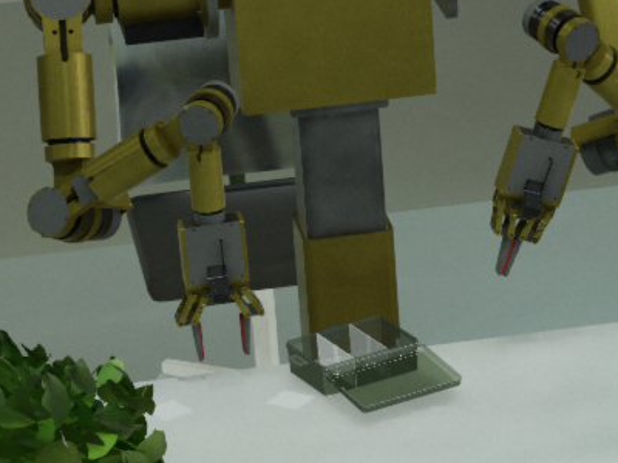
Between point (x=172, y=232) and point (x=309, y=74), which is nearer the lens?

Closer: point (x=309, y=74)

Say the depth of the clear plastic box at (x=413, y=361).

I'd estimate 443 cm.

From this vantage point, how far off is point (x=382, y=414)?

It's 435 cm away.

